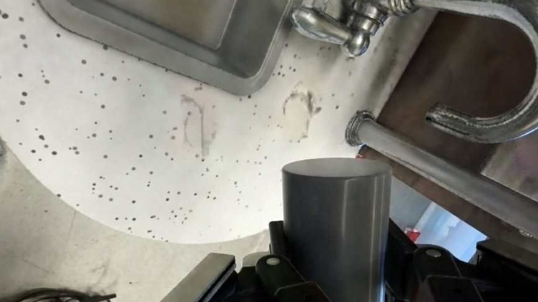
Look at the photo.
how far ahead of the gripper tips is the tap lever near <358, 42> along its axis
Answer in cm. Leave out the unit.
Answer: 17.3
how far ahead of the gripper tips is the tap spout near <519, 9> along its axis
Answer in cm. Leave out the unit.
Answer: 7.8
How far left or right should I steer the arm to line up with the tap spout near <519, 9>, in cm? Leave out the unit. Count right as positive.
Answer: 12.0
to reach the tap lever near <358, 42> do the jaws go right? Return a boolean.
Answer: true
